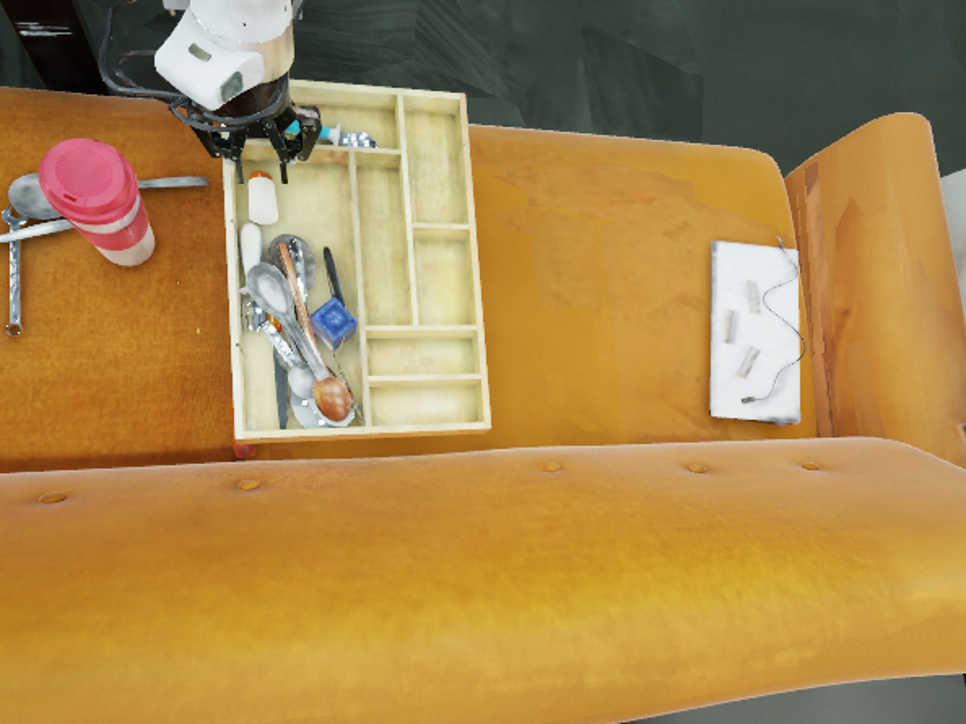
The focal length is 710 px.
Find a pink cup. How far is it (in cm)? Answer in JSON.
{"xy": [117, 246], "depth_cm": 87.2}
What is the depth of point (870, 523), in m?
0.769
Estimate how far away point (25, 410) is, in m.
0.894
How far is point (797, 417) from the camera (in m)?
1.160
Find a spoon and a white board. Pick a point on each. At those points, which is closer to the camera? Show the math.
Spoon: at (274, 295), depth ≈ 85.5 cm
White board: at (750, 300), depth ≈ 118.2 cm
Depths: 85.5 < 118.2
Closer: spoon
